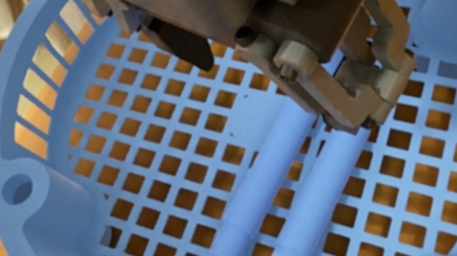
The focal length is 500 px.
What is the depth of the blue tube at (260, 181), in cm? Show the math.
Real span ≈ 2.1 cm
Endpoints: (247, 175), (278, 190)
Span in the image = √((278 − 247)² + (190 − 175)²) = 34 px
Distance from the camera = focal length × real span / span in the image = 500 × 2.1 / 34 = 30.9 cm
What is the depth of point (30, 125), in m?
0.33
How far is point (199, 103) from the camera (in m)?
0.35
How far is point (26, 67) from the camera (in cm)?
33.2
